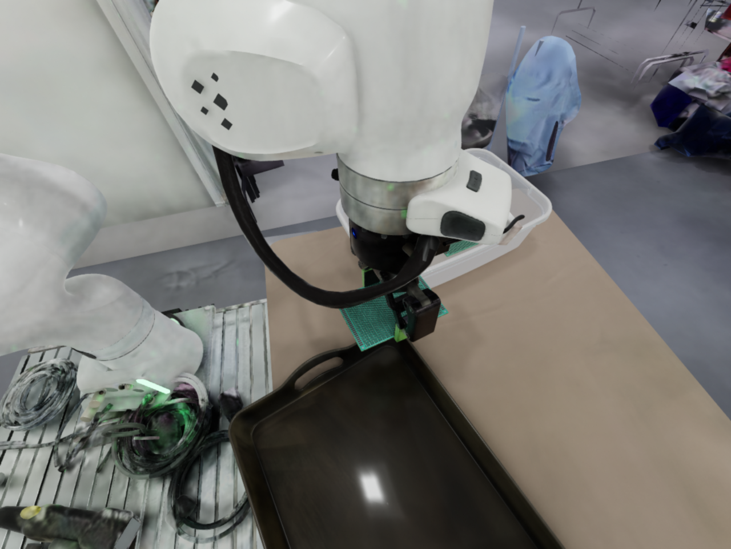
> Depth reading at point x=247, y=180? (in meters) Reply in plain English.
In camera coordinates, point x=247, y=180 has a depth of 2.002 m.
> what's the gap in depth from point x=625, y=531 to point x=199, y=516
(in meters) Reply in plain English.
The range offset of point x=199, y=516 beyond point x=625, y=531 is 0.146 m.
> Find the distance between the coiled cables at x=133, y=476 and the camera. (in meters) Reply in plain English.
Along the camera's viewing axis, the coiled cables at x=133, y=476 are 0.528 m out.
> What is the distance between the camera and point x=179, y=7? (in meters) Reply in plain English.
The distance from the camera to point x=179, y=7 comes out to 0.144 m.
